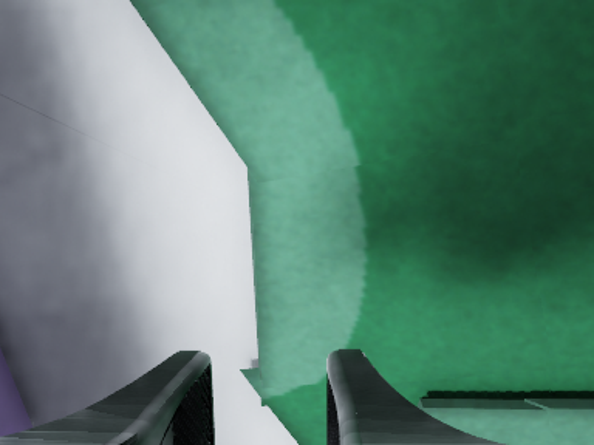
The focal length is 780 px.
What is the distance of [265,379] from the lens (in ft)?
0.676

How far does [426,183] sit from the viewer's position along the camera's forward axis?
0.166 meters

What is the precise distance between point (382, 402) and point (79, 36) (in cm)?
10.4

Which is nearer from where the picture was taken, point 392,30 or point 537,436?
point 392,30

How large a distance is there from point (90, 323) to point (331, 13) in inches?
4.42

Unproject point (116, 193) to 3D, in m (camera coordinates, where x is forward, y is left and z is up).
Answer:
(0.190, 0.043, 0.007)

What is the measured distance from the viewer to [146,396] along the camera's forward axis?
12.2cm

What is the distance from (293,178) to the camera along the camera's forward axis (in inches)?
6.77

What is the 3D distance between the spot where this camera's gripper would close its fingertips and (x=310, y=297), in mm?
40

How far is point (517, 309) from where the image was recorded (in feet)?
0.587

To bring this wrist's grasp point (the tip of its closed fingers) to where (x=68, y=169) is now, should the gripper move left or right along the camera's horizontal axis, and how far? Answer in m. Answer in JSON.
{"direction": "left", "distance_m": 0.049}

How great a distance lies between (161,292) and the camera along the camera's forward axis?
0.669 ft

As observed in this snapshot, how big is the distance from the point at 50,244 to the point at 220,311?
0.152 feet

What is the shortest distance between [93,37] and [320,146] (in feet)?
0.176

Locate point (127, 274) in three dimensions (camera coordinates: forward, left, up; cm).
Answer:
(20.3, 4.3, -1.3)

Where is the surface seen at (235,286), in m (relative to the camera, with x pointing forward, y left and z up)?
(0.198, 0.015, -0.016)

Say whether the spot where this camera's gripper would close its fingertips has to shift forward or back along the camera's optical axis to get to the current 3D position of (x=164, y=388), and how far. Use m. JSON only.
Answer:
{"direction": "back", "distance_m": 0.028}

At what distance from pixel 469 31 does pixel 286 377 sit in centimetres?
10.2

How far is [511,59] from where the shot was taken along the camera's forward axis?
148 millimetres

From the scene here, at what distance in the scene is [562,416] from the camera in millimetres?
187

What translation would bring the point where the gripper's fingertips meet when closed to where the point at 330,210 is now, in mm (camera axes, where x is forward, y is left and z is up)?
(21, -13, 38)

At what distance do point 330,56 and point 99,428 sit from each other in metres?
0.085

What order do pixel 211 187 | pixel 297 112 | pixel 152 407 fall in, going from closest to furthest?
pixel 152 407 → pixel 297 112 → pixel 211 187

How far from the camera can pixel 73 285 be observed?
0.208 meters

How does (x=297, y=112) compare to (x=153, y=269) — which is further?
(x=153, y=269)

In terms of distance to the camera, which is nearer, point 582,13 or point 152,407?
point 152,407

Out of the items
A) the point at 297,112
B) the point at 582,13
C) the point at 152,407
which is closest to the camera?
the point at 152,407
